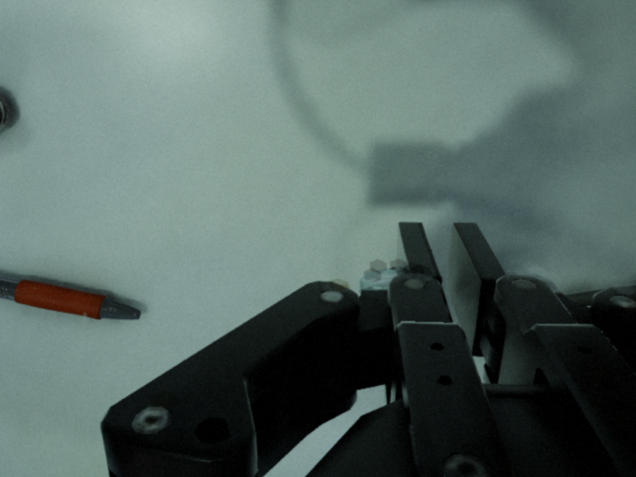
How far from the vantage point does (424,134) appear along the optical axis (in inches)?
9.22

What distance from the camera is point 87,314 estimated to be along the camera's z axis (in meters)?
0.259

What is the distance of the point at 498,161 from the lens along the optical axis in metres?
0.238

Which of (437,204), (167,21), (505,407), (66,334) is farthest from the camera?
(66,334)

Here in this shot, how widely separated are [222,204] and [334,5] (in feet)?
0.307

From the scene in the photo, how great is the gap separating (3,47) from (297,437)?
19.9cm

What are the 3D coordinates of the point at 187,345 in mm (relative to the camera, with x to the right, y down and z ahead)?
(-63, 52, 278)

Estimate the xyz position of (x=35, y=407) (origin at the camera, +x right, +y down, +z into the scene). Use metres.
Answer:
(-0.146, 0.088, 0.296)

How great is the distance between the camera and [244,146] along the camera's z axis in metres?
0.238

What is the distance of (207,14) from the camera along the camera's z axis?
21.7 cm

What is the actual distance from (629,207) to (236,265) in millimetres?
172

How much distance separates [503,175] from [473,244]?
10.0 cm

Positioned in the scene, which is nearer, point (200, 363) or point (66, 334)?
point (200, 363)

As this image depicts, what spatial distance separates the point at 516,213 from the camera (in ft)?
0.810

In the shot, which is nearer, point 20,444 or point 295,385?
point 295,385

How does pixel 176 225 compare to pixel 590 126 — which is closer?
pixel 590 126

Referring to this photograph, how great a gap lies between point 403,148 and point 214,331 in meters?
0.124

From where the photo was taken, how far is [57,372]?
0.940ft

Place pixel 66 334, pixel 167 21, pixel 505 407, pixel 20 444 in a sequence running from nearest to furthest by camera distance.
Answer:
pixel 505 407 → pixel 167 21 → pixel 66 334 → pixel 20 444

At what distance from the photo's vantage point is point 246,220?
0.824 feet

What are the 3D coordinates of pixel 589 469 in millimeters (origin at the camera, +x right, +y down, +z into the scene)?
(38, 32, 81)

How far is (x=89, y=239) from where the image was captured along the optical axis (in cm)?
25.7

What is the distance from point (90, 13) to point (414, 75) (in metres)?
0.128
